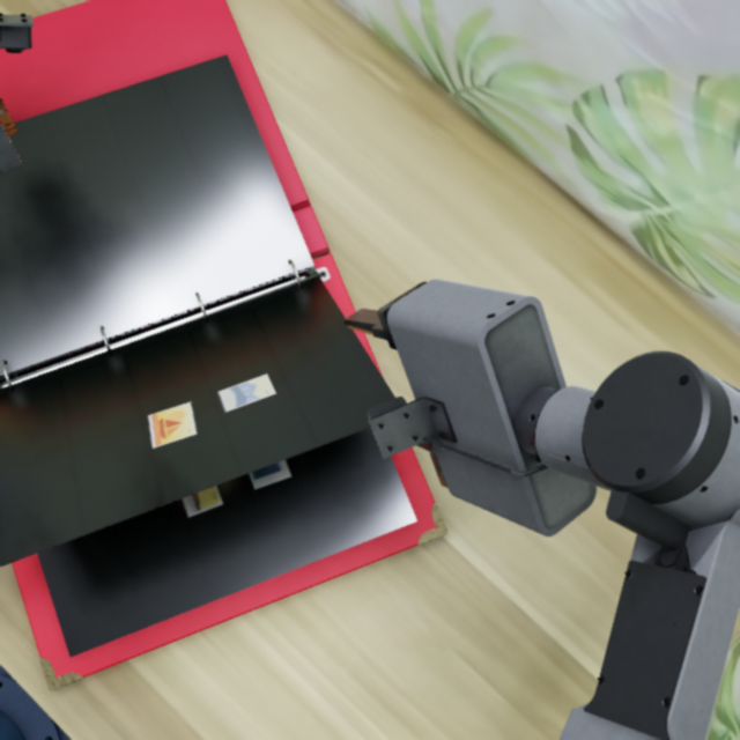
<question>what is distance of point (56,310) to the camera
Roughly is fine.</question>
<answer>approximately 90 cm</answer>
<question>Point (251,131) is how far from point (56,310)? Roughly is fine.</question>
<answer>approximately 23 cm</answer>
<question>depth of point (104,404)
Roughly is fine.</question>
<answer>approximately 83 cm</answer>
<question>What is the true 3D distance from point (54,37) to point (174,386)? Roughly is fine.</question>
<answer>approximately 38 cm</answer>
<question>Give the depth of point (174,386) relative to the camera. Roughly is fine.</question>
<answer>approximately 83 cm</answer>
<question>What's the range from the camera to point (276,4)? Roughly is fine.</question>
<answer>approximately 102 cm</answer>
